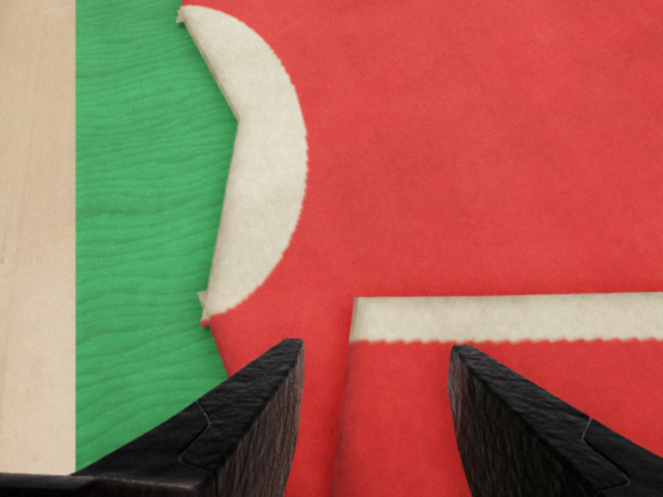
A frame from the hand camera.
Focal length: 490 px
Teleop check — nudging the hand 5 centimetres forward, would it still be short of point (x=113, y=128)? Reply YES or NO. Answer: YES
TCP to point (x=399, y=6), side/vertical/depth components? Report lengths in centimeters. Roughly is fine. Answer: 1 centimetre right, then 10 centimetres up, then 16 centimetres forward
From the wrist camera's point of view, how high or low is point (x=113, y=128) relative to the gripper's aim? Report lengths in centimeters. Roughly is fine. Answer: 4 centimetres up
